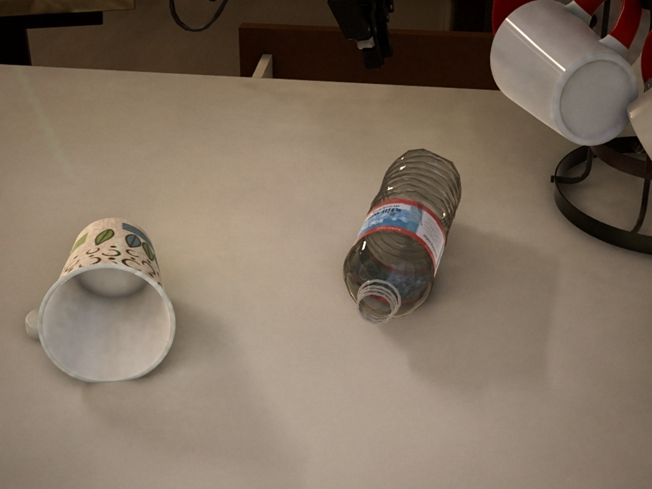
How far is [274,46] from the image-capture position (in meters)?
1.452

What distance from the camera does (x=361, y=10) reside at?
4.126 feet

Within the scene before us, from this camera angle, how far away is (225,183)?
1.000 meters

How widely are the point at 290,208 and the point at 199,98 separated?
0.822ft

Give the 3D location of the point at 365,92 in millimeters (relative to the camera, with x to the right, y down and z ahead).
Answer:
(40, -157, 1173)

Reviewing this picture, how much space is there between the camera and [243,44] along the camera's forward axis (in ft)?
4.779

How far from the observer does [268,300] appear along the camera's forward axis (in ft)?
2.756

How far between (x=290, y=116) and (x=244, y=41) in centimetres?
36.5

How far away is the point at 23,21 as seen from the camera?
1.599m

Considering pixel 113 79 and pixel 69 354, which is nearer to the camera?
pixel 69 354

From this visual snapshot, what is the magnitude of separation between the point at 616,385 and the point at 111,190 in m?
0.465

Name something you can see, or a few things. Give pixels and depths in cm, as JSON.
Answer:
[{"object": "patterned paper cup", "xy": [124, 319], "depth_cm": 81.6}, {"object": "clear plastic bottle", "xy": [395, 235], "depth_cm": 79.4}, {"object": "mug tree", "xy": [635, 244], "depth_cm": 89.6}]

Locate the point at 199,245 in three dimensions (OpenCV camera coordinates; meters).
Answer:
(-0.101, 0.001, 0.908)

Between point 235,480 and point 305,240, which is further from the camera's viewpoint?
point 305,240

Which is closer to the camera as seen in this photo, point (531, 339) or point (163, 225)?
point (531, 339)

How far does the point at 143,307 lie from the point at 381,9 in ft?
1.952

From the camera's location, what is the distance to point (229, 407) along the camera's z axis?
73.4 cm

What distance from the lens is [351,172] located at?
1017 mm
